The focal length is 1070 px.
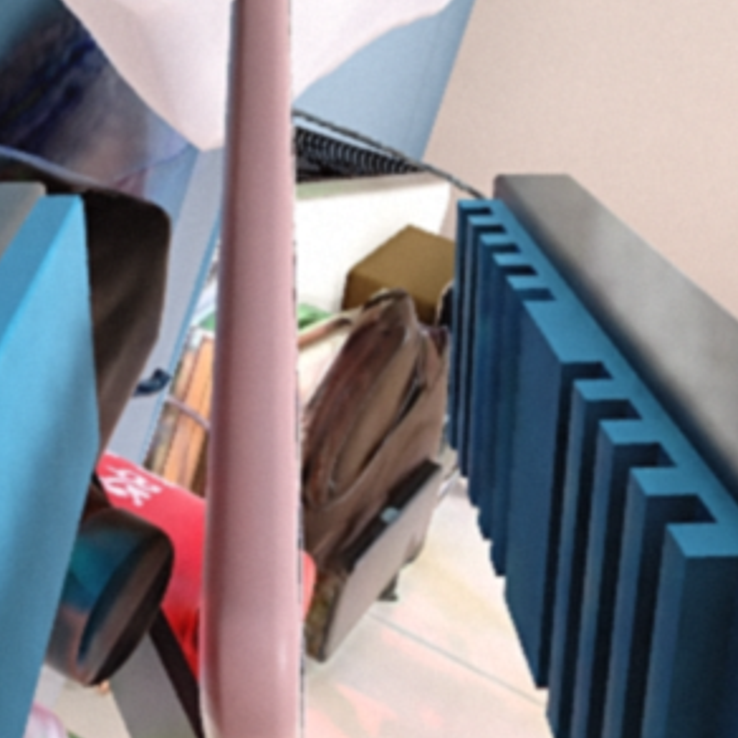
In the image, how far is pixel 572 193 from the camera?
0.077 m

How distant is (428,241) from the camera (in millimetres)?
866

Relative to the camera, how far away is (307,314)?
2.327 ft

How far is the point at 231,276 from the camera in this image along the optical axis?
0.461 ft

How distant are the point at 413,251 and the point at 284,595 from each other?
0.742m

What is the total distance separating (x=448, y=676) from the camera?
0.692 metres

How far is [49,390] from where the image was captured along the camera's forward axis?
65 mm

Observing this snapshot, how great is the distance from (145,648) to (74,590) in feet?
0.146

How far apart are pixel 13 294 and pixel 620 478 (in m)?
0.034

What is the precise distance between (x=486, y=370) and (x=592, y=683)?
0.024 m

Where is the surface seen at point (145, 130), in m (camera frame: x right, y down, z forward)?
(-0.063, -0.067, 0.292)

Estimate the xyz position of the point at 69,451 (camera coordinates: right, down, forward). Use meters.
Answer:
(-0.020, 0.005, 0.073)

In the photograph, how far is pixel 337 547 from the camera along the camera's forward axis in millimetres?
625

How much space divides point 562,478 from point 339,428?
526 mm

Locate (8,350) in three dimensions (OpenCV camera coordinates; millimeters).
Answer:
(-19, -1, 54)

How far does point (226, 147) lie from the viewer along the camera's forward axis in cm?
15.9

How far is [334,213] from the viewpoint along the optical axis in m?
0.733

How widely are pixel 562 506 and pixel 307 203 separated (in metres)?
0.644
